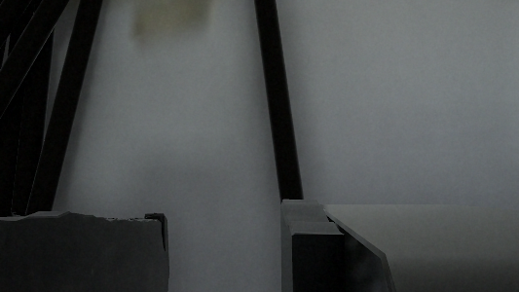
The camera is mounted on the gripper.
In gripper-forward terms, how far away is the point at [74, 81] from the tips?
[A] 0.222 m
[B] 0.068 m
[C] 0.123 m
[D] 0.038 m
D

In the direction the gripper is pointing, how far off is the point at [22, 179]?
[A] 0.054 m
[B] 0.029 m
B

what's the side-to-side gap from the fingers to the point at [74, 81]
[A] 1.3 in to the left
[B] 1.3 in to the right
A

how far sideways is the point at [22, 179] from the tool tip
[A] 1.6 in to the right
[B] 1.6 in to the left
B

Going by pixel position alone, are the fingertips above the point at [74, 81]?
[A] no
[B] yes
A

